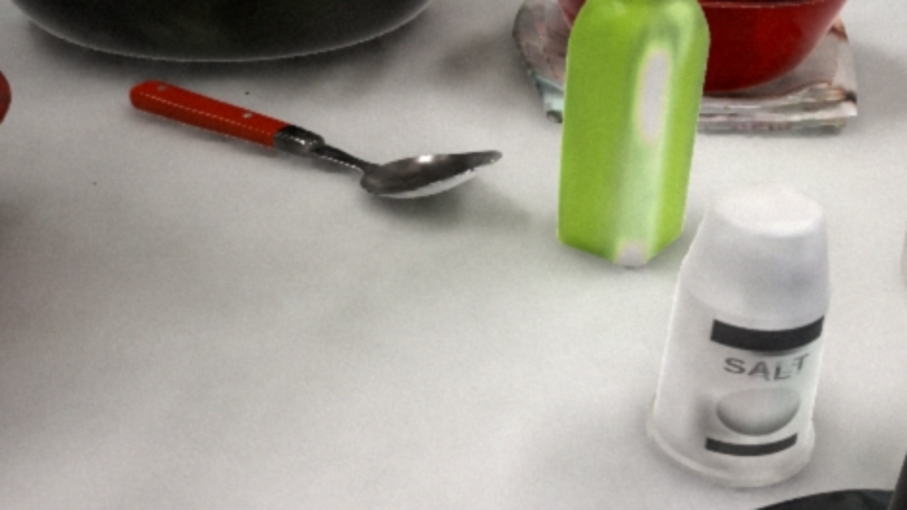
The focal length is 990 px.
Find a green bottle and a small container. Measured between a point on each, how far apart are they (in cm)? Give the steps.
Green bottle: at (636, 87), depth ≈ 30.9 cm
Small container: at (753, 306), depth ≈ 23.1 cm
Difference in the image plane ≈ 7.6 cm
Depth difference = 30.9 - 23.1 = 7.8 cm
Distance = √(difference in the image plane² + depth difference²) = √(7.6² + 7.8²) = 10.9 cm
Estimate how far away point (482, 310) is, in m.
0.320
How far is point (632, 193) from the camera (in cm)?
32.9
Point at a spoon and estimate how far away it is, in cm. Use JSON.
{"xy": [160, 97], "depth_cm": 42.4}
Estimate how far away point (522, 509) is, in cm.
24.8
